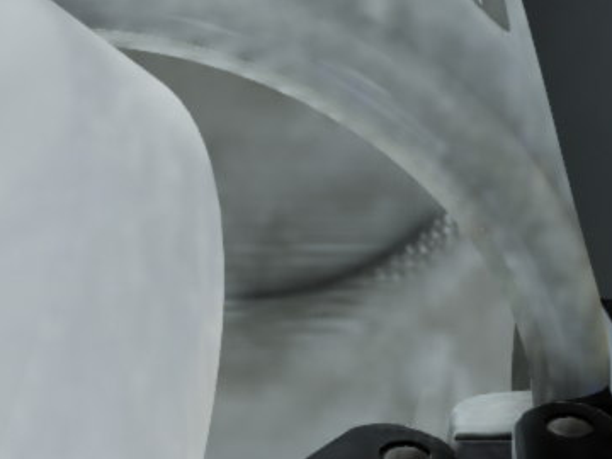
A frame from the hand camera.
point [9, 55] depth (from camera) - 0.087 meters
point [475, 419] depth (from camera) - 0.136 meters
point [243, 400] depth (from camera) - 0.251 meters
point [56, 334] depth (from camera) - 0.061 meters
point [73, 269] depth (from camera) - 0.064 meters
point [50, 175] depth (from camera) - 0.070 meters
